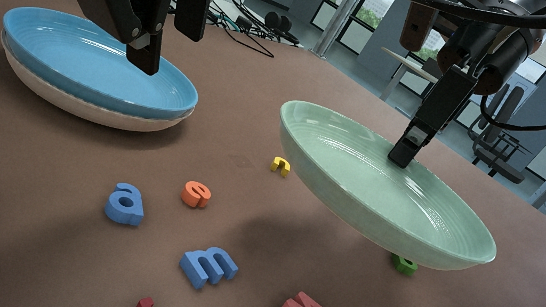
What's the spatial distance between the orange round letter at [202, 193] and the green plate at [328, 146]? about 4.9 inches
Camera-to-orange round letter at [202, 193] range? about 14.4 inches
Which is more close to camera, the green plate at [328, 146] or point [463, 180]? the green plate at [328, 146]
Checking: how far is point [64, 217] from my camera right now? about 11.0 inches
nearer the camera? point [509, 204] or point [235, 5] point [509, 204]
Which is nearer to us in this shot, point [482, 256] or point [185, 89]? point [482, 256]
